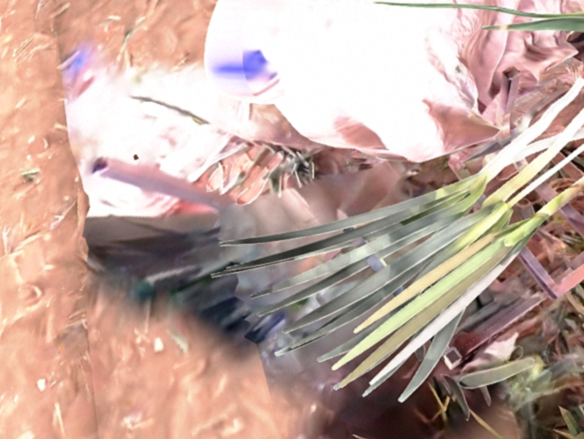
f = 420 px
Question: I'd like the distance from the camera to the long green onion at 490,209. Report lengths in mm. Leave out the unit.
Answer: 788

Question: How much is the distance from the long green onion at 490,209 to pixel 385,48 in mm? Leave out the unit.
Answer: 384

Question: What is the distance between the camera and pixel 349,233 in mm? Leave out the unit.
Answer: 813

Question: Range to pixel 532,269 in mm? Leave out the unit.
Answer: 765

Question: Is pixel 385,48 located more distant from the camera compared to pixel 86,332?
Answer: No.

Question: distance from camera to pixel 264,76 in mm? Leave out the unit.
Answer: 856

